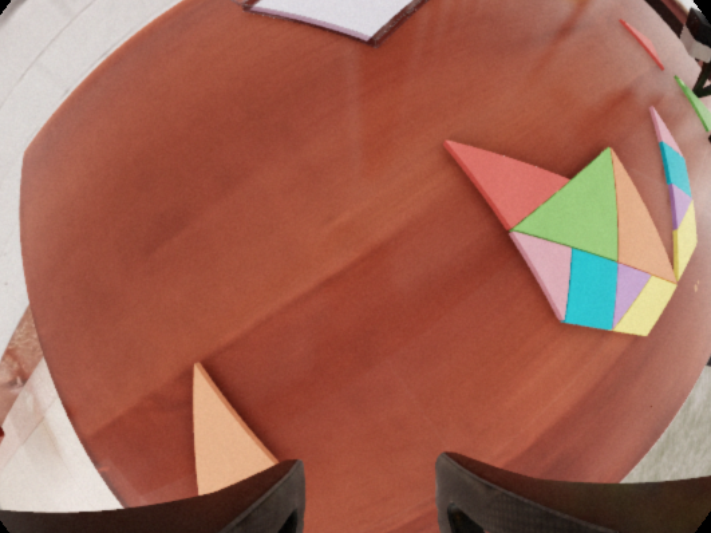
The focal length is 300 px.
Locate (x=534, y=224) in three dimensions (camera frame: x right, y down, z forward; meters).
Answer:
(0.087, -0.021, 0.126)

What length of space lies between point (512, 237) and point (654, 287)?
0.381ft

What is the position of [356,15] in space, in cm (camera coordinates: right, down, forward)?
(0.1, -16.5, 14.8)

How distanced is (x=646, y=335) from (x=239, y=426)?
23.4cm

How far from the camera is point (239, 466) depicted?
11.5 centimetres

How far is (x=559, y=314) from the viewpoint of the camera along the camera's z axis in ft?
0.40

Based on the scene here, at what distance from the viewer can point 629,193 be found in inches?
5.02

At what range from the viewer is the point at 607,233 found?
4.92 inches

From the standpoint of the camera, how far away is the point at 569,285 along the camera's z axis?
123 millimetres

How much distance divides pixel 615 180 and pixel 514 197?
8.4cm

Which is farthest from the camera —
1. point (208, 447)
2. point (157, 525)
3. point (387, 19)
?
point (387, 19)

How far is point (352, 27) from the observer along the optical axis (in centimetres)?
14.6

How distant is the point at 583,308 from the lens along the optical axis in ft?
0.40

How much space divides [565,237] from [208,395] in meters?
0.19

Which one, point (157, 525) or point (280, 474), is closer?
point (157, 525)

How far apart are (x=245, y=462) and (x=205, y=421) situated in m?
0.03

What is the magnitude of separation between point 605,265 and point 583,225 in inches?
1.05

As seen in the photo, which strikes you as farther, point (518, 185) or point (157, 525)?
point (518, 185)

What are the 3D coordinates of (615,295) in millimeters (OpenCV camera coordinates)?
(144, 16, 121)

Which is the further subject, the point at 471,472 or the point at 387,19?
the point at 387,19

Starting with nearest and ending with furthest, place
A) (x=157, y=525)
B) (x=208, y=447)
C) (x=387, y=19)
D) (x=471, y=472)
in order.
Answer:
(x=157, y=525)
(x=471, y=472)
(x=208, y=447)
(x=387, y=19)

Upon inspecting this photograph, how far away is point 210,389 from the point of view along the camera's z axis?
0.395 feet

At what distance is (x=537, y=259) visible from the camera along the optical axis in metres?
0.12
